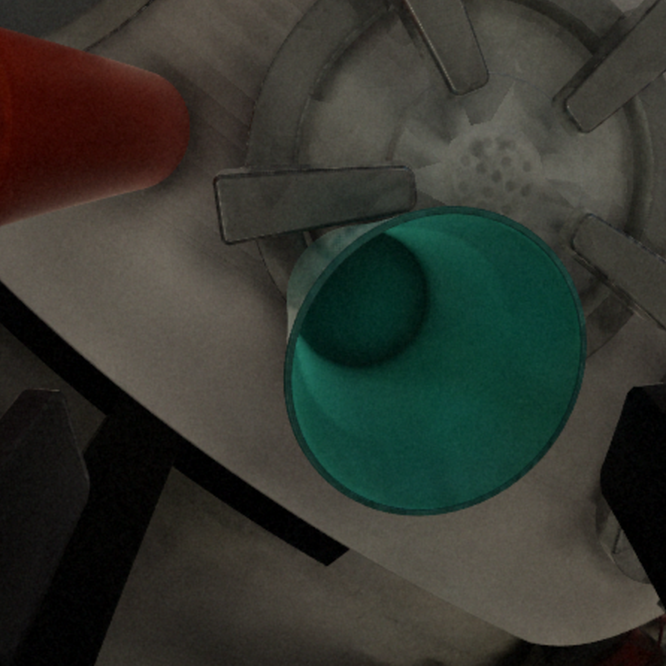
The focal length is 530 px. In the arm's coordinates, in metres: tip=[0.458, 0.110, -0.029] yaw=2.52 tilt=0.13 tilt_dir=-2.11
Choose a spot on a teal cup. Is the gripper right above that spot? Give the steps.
Teal cup: at (417, 387)
Spot straight below the gripper: (342, 306)
Gap right in the picture: about 0.017 m
Gap up in the picture: about -0.012 m
Picture right, in the arm's axes = (cos(yaw), sin(yaw)) = (cos(2.52), sin(2.52)) = (-0.813, 0.582)
Picture up, in the arm's axes = (-sin(yaw), cos(yaw)) = (-0.582, -0.813)
Move = gap right * picture right + gap up * picture up = 0.017 * (-0.813, 0.582) + (-0.012) * (-0.582, -0.813) = (-0.007, 0.020) m
Goal = tip + move = (0.458, 0.110) + (-0.007, 0.020) = (0.451, 0.130) m
Length of the move = sqrt((-0.007)^2 + 0.020^2) = 0.021 m
Lined up (within 0.02 m)? 0.021 >= 0.02, so no
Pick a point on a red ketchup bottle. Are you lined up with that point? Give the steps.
Red ketchup bottle: at (70, 96)
Spot straight below the gripper: (342, 306)
Gap right in the picture: about -0.046 m
Gap up in the picture: about 0.052 m
Picture right, in the arm's axes = (cos(yaw), sin(yaw)) = (cos(2.52), sin(2.52)) = (-0.813, 0.582)
Picture up, in the arm's axes = (-sin(yaw), cos(yaw)) = (-0.582, -0.813)
Move = gap right * picture right + gap up * picture up = -0.046 * (-0.813, 0.582) + 0.052 * (-0.582, -0.813) = (0.007, -0.069) m
Goal = tip + move = (0.458, 0.110) + (0.007, -0.069) = (0.465, 0.041) m
Length of the move = sqrt(0.007^2 + (-0.069)^2) = 0.069 m
Lined up (within 0.02 m)? 0.069 >= 0.02, so no
